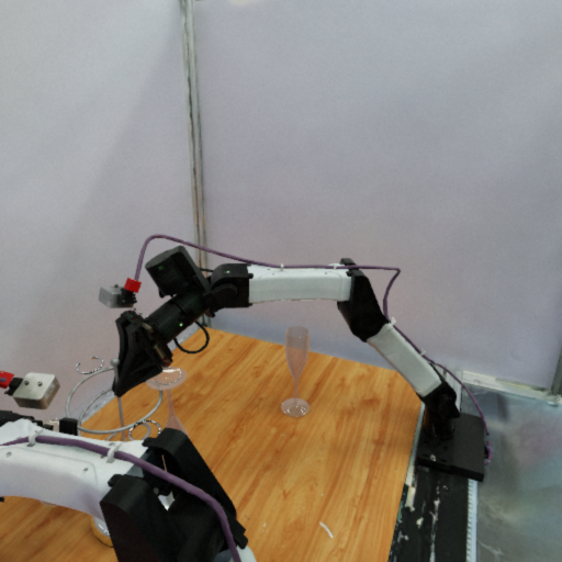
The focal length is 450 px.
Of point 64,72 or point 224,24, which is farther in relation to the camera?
point 224,24

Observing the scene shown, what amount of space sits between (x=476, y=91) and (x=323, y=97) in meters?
0.36

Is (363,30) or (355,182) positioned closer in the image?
(363,30)

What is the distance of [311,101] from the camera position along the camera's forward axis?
44.91 inches

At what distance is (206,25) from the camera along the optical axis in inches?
46.17

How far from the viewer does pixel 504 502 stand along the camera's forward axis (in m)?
0.83

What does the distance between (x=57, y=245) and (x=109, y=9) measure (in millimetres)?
514

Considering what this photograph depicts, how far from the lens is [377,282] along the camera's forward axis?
4.090ft

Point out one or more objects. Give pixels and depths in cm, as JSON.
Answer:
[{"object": "clear champagne flute", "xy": [293, 409], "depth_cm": 106.8}, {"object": "silver wine glass rack", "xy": [141, 422], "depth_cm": 67.8}]

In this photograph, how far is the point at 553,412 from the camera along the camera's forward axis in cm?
107.7

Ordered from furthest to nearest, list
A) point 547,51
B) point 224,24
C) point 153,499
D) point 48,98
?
point 224,24 > point 547,51 > point 48,98 > point 153,499

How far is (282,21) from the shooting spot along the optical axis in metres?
1.10

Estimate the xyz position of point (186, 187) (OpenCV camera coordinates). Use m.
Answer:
(-0.279, -0.276, 1.316)

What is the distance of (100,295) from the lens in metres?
0.69

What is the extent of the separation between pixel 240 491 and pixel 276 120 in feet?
2.95

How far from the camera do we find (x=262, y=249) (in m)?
1.35

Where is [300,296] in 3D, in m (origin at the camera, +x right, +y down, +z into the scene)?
(0.034, 0.028, 0.784)

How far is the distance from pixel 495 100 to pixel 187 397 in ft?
3.27
